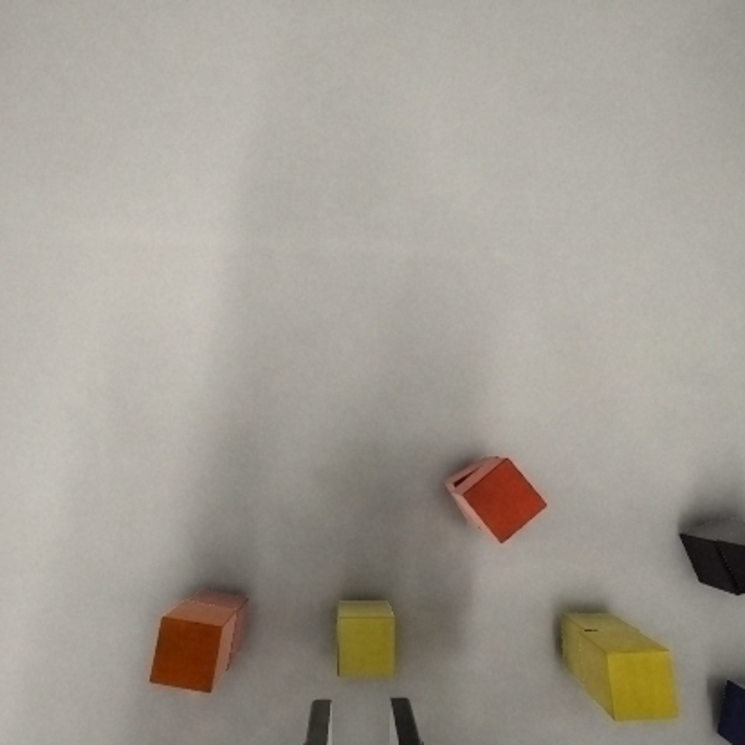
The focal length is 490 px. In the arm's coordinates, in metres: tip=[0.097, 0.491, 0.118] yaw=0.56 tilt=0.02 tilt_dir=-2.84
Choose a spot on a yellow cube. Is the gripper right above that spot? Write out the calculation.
Yellow cube: at (359, 648)
Where the gripper would land: (360, 649)
Offset right in the image ≈ 0.000 m
Offset up in the image ≈ 0.001 m
Image right, in the arm's axes = (cos(yaw), sin(yaw)) = (cos(0.56), sin(0.56)) = (0.847, 0.531)
Image up, in the arm's axes = (-sin(yaw), cos(yaw)) = (-0.531, 0.847)
Move = offset right × image right + offset up × image up = 0.000 × (0.847, 0.531) + 0.001 × (-0.531, 0.847) = (-0.001, 0.001) m
Goal = tip + move = (0.097, 0.491) + (-0.001, 0.001) = (0.096, 0.492) m
Length of the move = √((-0.001)² + 0.001²) = 0.001 m
Lined up (within 0.02 m)? 0.001 < 0.02, so yes
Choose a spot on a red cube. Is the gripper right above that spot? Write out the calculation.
Red cube: at (509, 507)
Where the gripper would land: (360, 649)
Offset right in the image ≈ 0.062 m
Offset up in the image ≈ 0.065 m
Image right, in the arm's axes = (cos(yaw), sin(yaw)) = (cos(0.56), sin(0.56)) = (0.847, 0.531)
Image up, in the arm's axes = (-sin(yaw), cos(yaw)) = (-0.531, 0.847)
Move = offset right × image right + offset up × image up = 0.062 × (0.847, 0.531) + 0.065 × (-0.531, 0.847) = (0.018, 0.088) m
Goal = tip + move = (0.097, 0.491) + (0.018, 0.088) = (0.115, 0.579) m
Length of the move = √(0.018² + 0.088²) = 0.090 m
Lined up (within 0.02 m)? 0.090 ≥ 0.02, so no
